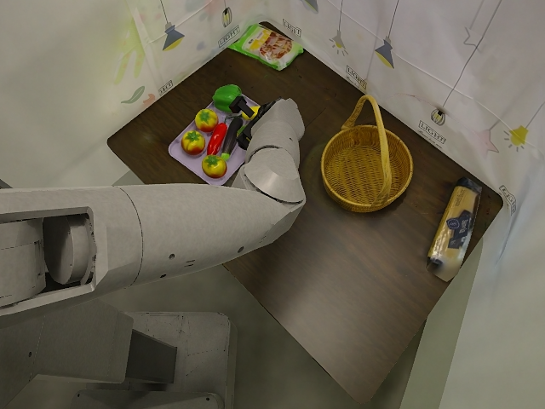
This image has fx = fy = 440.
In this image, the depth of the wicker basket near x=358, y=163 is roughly 1.3 m.
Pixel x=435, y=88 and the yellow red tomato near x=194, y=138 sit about 0.7 m from each other.
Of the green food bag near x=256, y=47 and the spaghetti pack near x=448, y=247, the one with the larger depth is the green food bag.
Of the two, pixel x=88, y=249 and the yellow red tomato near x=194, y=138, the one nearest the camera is pixel x=88, y=249.
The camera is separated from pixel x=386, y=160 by 1.0 m.
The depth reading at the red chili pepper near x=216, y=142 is 1.3 m.
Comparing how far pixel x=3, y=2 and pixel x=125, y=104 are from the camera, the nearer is pixel x=3, y=2.
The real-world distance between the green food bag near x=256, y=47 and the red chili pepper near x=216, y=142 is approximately 0.4 m.
